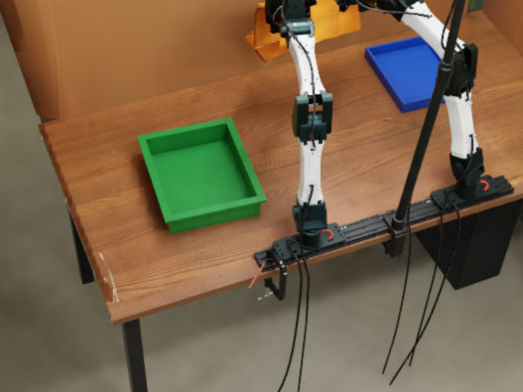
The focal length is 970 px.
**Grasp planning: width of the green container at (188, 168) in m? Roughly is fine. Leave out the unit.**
0.3

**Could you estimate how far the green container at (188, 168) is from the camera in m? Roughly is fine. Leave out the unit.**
2.9

